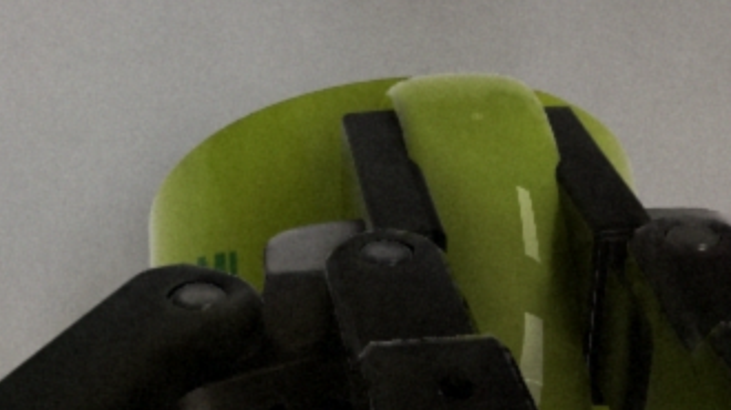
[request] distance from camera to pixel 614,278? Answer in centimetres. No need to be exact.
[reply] Looks like 14 cm.
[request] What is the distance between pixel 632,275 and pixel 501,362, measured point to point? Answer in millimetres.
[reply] approx 32 mm
